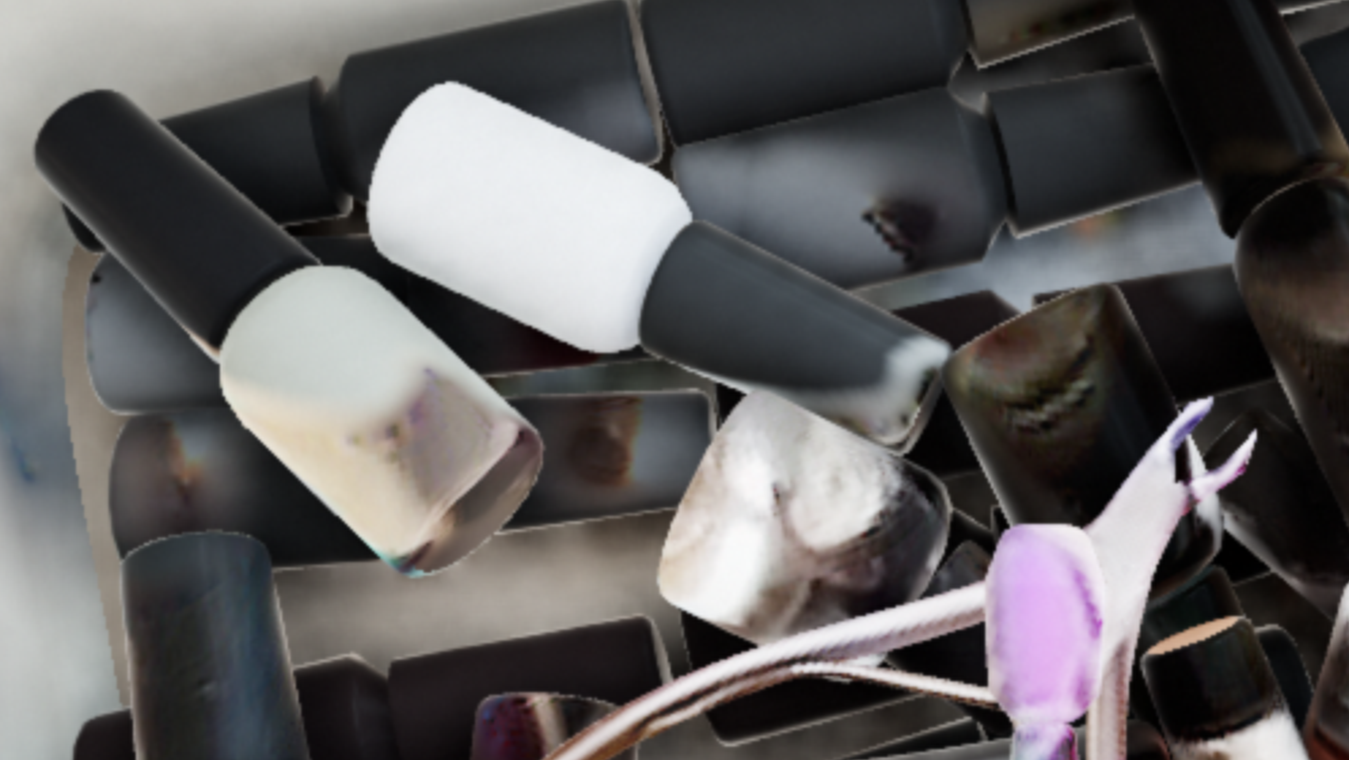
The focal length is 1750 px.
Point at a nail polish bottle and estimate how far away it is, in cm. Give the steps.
Pixel: (280, 365)
Edges: (51, 112), (496, 529)
Size in pixels = sqrt((496 - 51)**2 + (529 - 112)**2) = 610 px
Real size ~ 7.5 cm
Depth = focal length * real size / size in pixels = 1750 * 7.5 / 610 = 21.5 cm
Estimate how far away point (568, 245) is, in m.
0.208
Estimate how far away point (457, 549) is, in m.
0.217
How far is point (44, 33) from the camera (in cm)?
22.3
